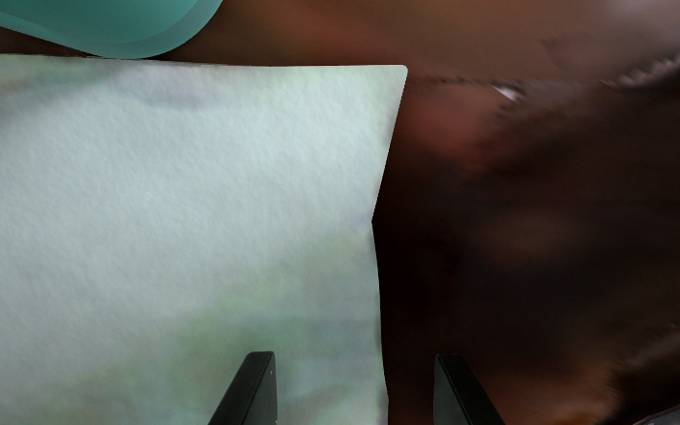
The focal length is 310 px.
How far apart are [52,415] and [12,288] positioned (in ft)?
0.154

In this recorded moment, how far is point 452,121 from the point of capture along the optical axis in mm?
87

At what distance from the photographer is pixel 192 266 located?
3.75 inches

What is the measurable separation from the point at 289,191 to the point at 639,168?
0.101m

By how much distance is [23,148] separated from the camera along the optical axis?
0.295 feet

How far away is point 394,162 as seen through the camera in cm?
8.9

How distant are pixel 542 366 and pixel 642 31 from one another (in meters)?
0.101

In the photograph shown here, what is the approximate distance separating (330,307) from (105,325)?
72 mm

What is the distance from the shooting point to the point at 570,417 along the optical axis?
3.97 inches

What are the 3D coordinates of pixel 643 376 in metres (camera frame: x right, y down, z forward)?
(0.100, 0.054, 0.097)

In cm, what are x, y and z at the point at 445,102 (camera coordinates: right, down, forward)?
(2.9, -3.1, 8.6)

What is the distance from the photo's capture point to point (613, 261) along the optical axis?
0.091 meters

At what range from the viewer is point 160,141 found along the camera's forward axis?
0.088 metres

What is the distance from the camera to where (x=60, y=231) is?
9.4cm

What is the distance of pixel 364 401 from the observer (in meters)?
0.100

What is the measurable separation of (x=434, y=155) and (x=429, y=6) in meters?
0.039

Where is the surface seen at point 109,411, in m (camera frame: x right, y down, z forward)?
(-0.078, 0.068, 0.107)

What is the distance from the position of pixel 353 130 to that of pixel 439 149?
0.084ft
